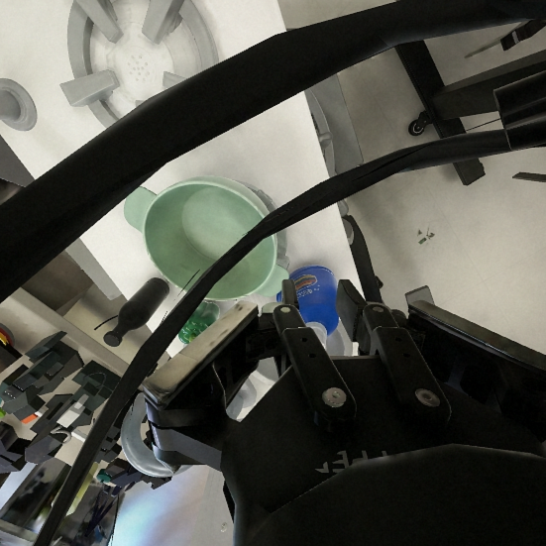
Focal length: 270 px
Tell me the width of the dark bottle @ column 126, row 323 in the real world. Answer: 3.0 cm
